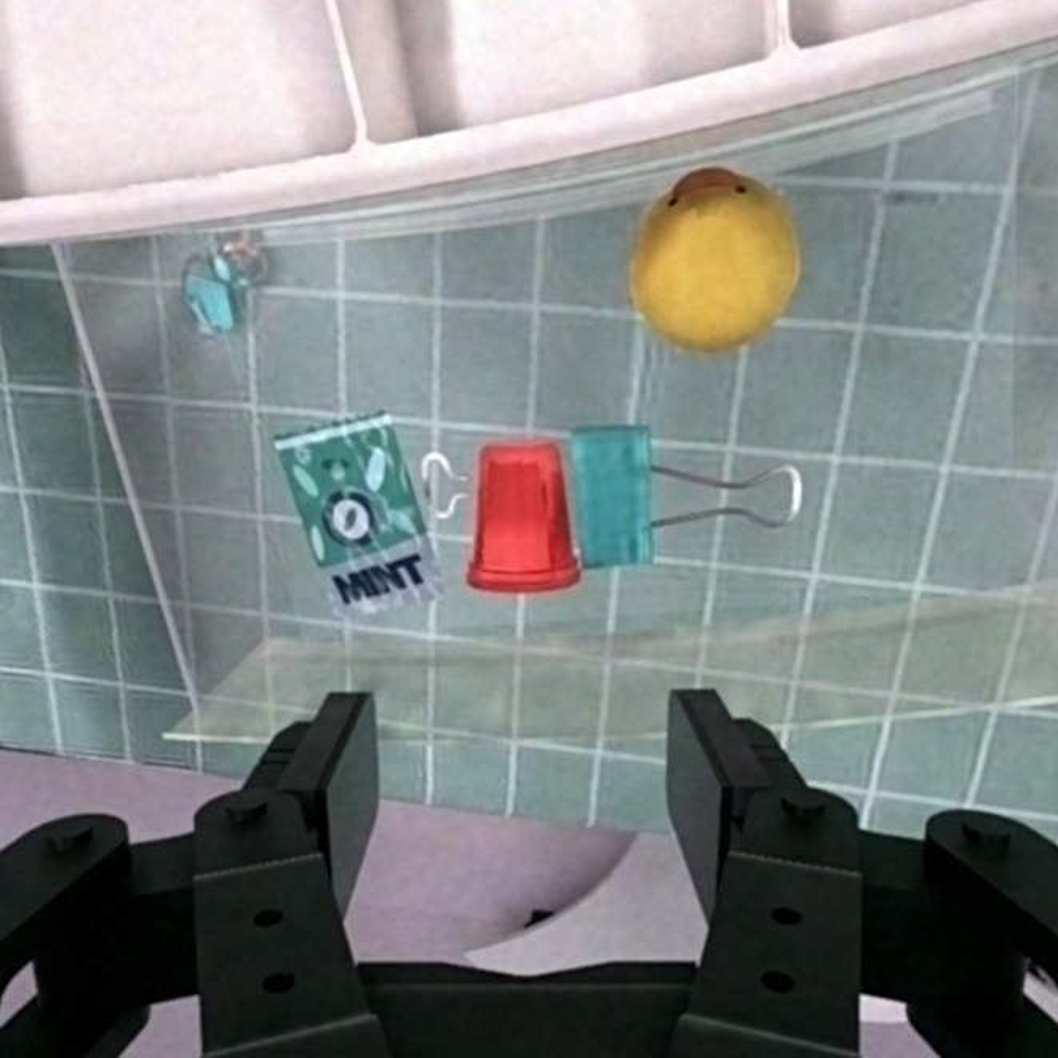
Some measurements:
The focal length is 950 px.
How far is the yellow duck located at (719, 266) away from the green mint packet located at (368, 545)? approx. 4.5 inches
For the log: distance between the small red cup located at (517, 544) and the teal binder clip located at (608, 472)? approx. 1.1 inches
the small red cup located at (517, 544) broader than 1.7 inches no
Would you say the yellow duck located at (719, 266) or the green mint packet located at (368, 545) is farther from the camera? the green mint packet
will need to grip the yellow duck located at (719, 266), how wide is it approx. 1.4 inches
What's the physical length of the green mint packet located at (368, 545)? approx. 2.0 inches
